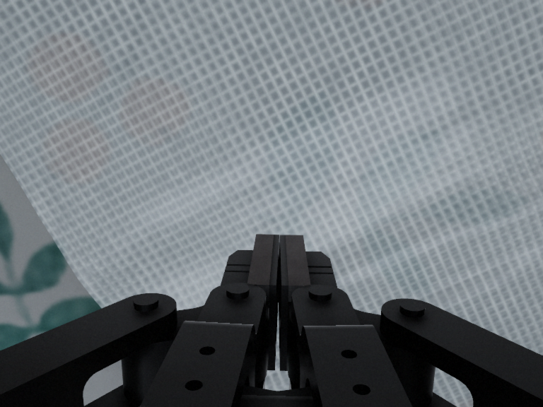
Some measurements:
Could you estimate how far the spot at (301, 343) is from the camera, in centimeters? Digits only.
9.7
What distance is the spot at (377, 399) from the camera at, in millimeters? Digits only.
74
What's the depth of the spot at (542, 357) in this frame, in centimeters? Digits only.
9.4
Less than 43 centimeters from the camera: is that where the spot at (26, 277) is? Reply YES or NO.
YES
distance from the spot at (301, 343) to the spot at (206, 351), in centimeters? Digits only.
1.9
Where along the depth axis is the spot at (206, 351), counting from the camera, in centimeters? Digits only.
8.7
